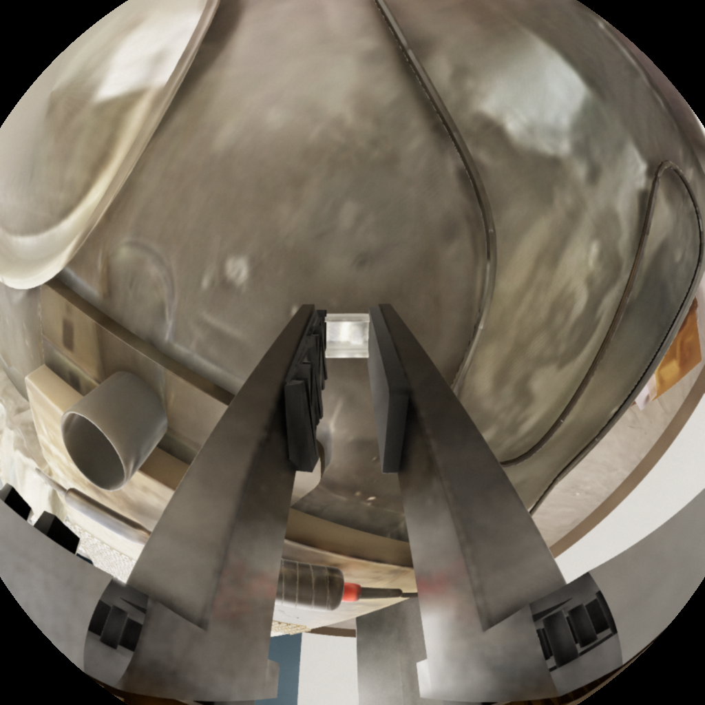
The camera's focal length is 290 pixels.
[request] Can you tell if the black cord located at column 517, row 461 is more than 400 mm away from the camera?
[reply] No.
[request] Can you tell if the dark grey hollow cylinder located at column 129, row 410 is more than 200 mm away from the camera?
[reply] No.
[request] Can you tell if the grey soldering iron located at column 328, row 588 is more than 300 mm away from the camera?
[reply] No.
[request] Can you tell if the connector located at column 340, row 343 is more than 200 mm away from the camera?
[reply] No.
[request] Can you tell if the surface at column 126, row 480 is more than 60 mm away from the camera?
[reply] Yes.
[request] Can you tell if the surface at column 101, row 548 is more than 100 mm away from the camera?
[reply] Yes.
